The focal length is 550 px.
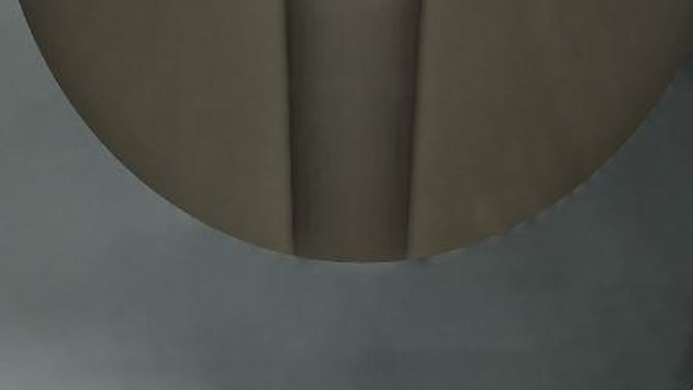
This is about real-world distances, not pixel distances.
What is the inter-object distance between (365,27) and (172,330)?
0.109 m

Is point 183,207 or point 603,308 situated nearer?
point 603,308

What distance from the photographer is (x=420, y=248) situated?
0.362 feet

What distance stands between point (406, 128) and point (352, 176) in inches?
0.69

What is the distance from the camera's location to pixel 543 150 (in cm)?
3.8

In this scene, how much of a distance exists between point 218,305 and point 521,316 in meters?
0.010

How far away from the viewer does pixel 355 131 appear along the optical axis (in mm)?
130

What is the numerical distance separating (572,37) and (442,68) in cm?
5.3

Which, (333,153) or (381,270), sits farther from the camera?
(333,153)

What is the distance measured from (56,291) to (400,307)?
0.011 m

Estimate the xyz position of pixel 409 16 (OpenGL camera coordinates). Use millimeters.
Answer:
(14, 39, -119)

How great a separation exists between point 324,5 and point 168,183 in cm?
8.2

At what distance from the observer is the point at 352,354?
19mm

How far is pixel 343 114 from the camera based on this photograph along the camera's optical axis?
0.128 metres

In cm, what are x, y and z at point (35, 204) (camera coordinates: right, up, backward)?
(-1.0, 0.0, -1.7)

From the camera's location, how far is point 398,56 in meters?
0.122

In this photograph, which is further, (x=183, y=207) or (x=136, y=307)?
(x=183, y=207)

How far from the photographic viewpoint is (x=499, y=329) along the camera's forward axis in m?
0.019

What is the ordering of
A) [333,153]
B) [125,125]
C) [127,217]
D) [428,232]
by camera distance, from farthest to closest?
[333,153] > [428,232] > [125,125] > [127,217]

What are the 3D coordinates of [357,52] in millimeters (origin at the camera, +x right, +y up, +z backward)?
(3, 32, -122)

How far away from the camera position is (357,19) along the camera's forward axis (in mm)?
119

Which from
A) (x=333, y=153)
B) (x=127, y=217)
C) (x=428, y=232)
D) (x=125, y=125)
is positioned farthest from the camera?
(x=333, y=153)

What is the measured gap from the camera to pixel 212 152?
62 mm
